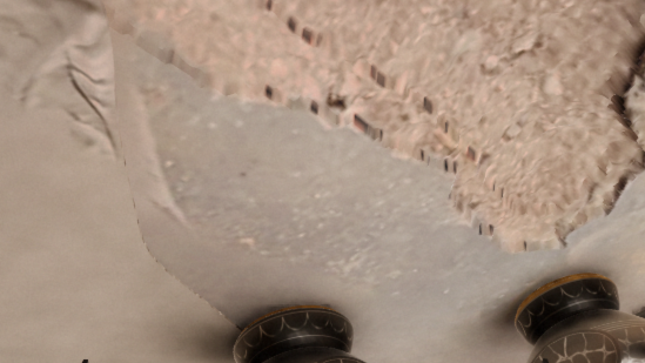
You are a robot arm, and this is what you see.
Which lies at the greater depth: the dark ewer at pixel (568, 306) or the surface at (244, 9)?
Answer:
The dark ewer at pixel (568, 306)
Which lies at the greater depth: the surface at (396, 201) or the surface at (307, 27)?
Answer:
The surface at (396, 201)
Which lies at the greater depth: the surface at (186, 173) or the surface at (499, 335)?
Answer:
The surface at (499, 335)
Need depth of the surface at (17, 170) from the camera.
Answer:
342 mm
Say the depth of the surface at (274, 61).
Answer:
336 mm
